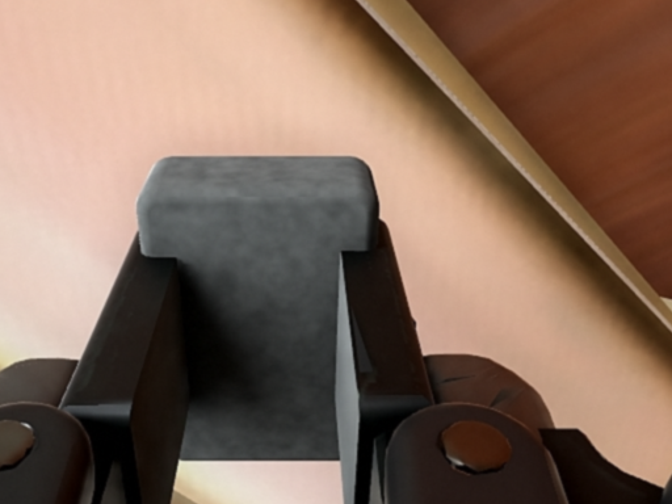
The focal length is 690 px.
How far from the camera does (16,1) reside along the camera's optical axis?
0.088 m

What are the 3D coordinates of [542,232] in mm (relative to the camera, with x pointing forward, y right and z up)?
(112, 33, 3)

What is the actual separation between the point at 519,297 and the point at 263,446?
0.167 feet

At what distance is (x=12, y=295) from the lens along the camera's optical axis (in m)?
0.110

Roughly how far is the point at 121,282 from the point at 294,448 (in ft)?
0.117

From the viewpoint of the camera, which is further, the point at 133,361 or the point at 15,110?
the point at 15,110

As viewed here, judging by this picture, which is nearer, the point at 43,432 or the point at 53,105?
the point at 43,432

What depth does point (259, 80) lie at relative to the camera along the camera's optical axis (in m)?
0.096

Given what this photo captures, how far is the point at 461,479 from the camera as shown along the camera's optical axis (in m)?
0.048

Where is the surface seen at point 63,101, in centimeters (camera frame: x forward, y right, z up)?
(9.5, -3.9, 2.1)

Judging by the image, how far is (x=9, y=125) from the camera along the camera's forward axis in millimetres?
96

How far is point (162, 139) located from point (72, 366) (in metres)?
0.044

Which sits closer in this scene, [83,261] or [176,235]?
[176,235]

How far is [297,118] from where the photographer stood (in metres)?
0.099

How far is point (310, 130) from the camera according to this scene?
0.100 m

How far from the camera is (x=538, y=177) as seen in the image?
14.8 cm

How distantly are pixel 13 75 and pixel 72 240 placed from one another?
0.027m
